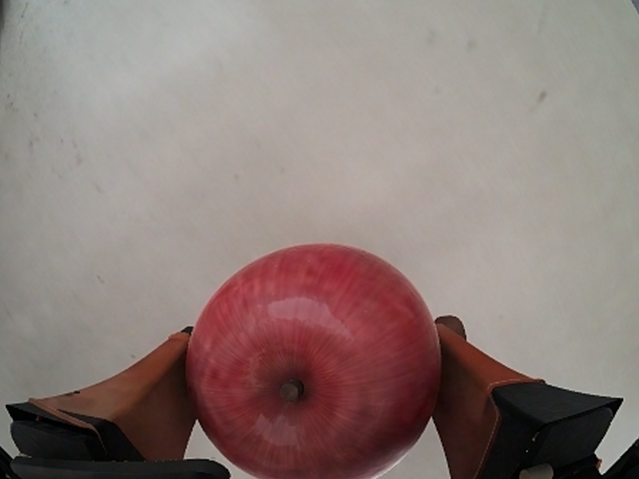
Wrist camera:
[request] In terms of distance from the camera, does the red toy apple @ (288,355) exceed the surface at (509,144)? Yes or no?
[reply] No
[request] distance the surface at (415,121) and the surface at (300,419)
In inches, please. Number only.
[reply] 6.1
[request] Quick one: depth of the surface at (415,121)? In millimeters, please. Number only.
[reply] 179
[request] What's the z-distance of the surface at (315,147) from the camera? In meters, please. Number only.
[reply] 0.176
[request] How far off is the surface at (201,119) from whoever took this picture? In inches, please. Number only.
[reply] 6.6
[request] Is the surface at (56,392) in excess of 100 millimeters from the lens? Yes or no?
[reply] Yes
